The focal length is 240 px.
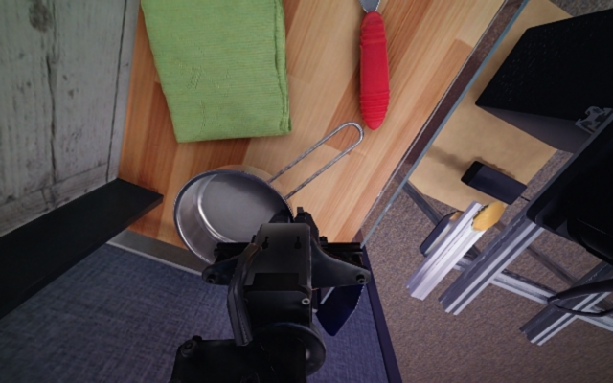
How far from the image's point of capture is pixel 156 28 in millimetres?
178

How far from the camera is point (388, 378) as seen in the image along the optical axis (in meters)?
0.277

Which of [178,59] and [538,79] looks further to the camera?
[538,79]

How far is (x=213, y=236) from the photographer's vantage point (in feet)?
0.750

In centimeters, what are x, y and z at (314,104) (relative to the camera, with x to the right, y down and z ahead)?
(0.7, -7.4, 20.8)

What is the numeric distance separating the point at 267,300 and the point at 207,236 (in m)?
0.153

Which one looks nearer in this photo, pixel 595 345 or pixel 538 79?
pixel 538 79

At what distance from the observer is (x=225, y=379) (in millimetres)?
76

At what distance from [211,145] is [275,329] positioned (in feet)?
0.586

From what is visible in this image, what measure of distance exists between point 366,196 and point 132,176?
0.232 m

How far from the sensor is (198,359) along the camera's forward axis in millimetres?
82

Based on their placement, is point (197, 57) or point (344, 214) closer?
point (197, 57)

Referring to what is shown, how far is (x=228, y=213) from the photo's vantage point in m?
0.221

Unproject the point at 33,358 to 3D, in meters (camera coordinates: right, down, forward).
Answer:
(-0.206, 0.126, 0.182)

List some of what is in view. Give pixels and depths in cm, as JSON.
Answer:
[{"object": "silver metal pan", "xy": [222, 202], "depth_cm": 21.6}]

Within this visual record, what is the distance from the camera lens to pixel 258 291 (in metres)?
0.089

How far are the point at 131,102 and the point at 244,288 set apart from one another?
0.676 feet

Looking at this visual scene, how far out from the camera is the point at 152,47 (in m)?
0.183
